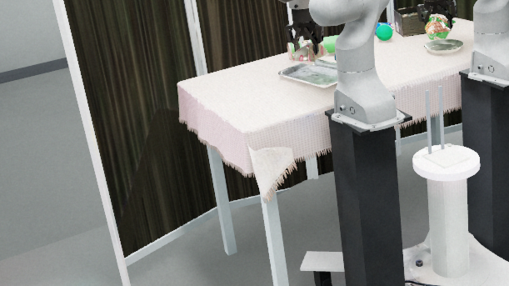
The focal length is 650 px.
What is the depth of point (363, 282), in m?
2.040
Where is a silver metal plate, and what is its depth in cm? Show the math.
Pixel: (431, 47)
Endpoints: (424, 46), (462, 46)
Span in the image = 462 - 424 = 38 px
Physical span ≈ 13.6 cm
Distance from the camera = focal length * physical span / span in the image = 650 * 13.6 / 38 = 232.6 cm
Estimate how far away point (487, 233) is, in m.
2.231
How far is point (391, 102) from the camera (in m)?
1.822
